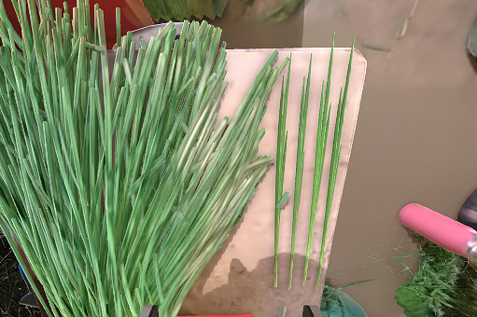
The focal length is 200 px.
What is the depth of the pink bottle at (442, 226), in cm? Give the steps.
Actual size ≈ 7.4 cm
Endpoints: (435, 243), (447, 217)
Apparent size = √((447 - 435)² + (243 - 217)²) = 29 px
Depth = focal length × actual size / apparent size = 200 × 7.4 / 29 = 51.0 cm
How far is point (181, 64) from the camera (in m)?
0.19
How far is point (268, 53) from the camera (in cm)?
20.4
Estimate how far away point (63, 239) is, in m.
0.19
